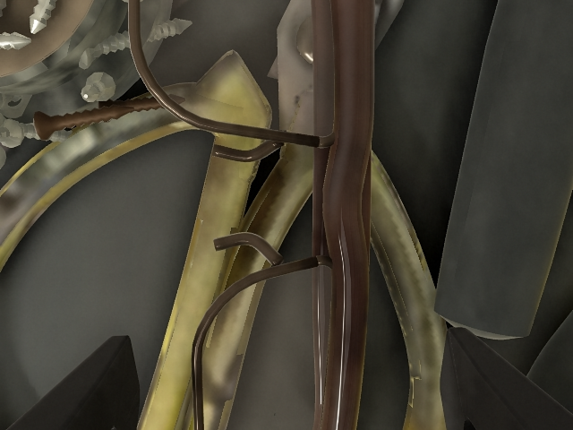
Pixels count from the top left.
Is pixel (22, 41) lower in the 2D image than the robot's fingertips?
no
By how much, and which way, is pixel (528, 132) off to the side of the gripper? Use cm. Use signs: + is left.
-4.3
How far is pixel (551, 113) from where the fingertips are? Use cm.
6.3
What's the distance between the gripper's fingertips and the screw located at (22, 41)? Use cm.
6.7
